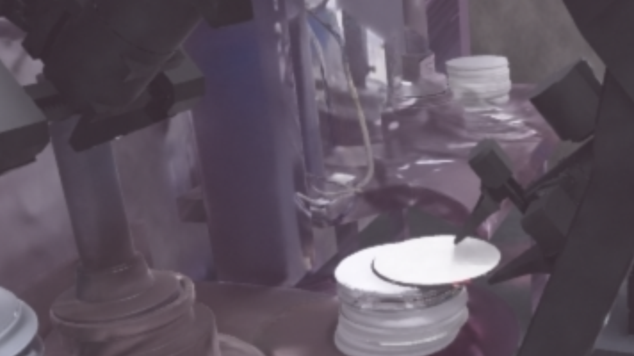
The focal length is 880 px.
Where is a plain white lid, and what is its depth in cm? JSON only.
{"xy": [406, 260], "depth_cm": 95.2}
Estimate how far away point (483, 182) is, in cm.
88.3
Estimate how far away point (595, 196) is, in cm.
42.6
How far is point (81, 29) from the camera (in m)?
0.503
